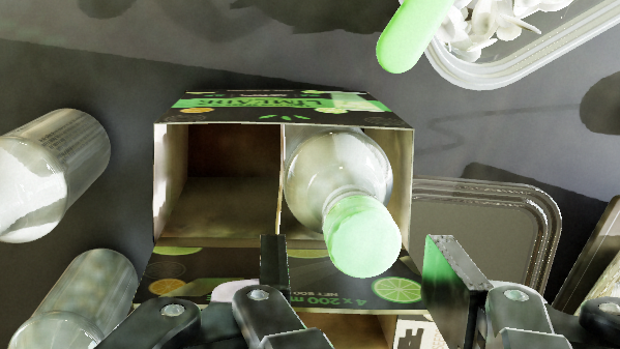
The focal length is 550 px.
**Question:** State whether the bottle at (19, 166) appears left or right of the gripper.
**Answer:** left

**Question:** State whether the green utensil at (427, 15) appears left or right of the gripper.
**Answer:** right

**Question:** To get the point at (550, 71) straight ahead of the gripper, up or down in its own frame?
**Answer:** up

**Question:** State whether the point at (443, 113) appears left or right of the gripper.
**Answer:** right

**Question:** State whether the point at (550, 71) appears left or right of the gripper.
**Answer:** right

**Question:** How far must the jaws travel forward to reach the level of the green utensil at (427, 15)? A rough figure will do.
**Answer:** 11 centimetres

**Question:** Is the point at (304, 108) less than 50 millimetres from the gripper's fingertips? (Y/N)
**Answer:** N

